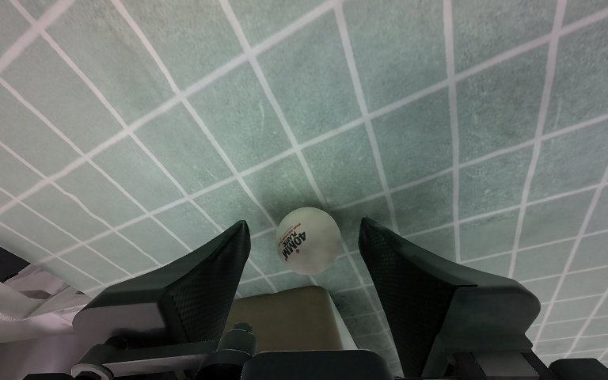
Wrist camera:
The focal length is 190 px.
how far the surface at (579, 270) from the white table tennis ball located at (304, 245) 0.239 m
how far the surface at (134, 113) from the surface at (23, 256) 0.203 m
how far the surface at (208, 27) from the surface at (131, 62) 0.042 m
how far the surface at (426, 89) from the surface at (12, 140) 0.230 m
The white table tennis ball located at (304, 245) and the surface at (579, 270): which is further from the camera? the surface at (579, 270)
